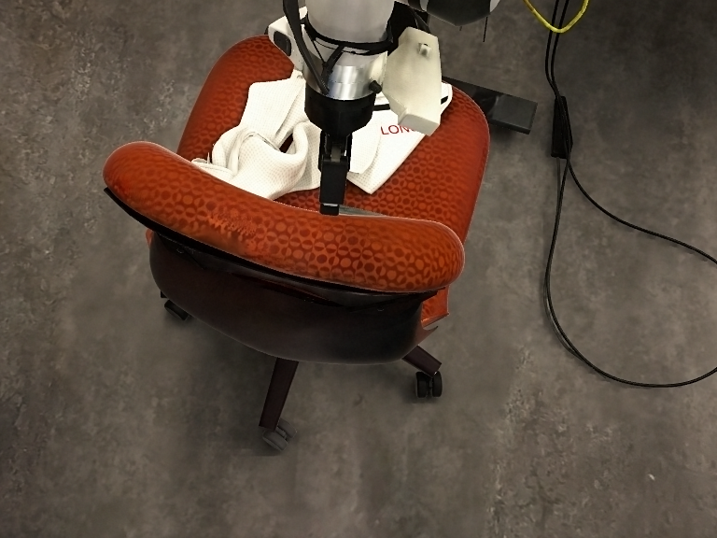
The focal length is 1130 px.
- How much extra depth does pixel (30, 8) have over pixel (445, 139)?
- 0.61 meters
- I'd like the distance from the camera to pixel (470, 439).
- 2.28 meters
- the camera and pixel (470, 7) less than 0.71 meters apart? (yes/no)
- no
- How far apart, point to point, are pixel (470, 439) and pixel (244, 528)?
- 0.48 meters
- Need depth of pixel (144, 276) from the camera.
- 2.36 meters
